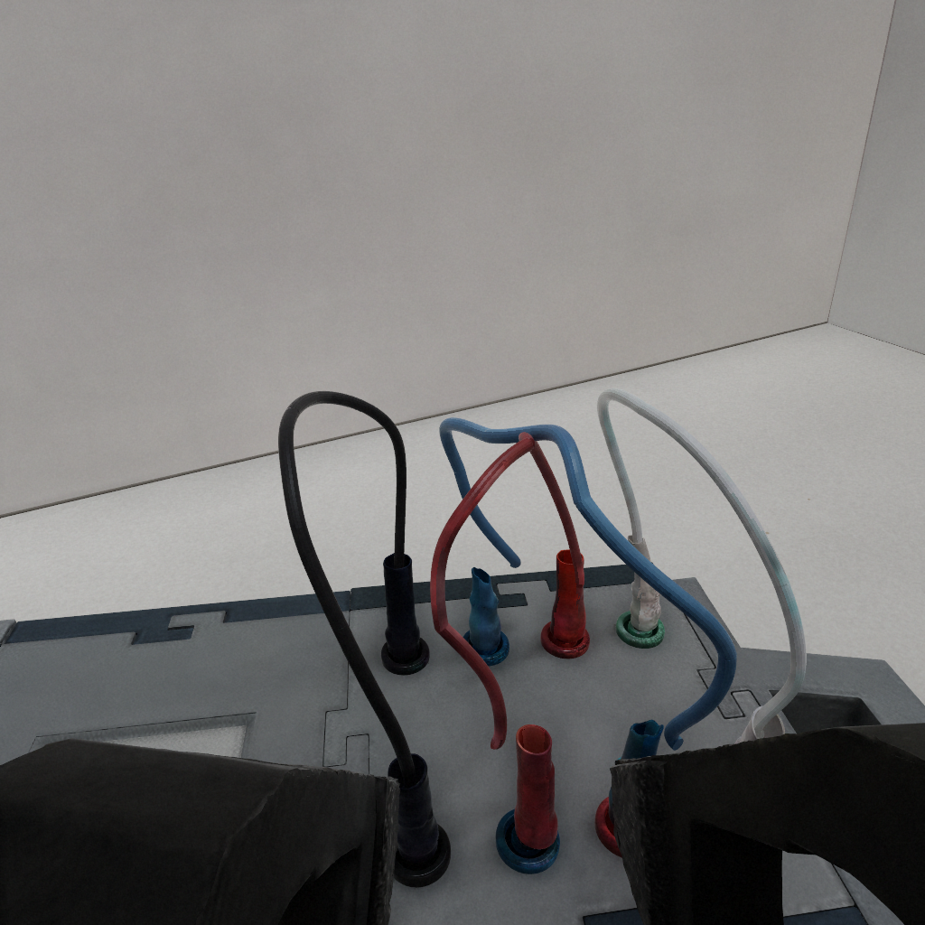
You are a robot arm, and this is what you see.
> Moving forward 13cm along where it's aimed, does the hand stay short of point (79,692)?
no
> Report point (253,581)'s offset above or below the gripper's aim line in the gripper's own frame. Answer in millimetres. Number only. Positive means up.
26
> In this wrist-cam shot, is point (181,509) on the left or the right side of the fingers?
left
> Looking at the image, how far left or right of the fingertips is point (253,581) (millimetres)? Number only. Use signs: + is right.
-115
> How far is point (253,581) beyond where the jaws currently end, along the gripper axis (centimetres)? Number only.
24.9
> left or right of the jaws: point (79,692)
left
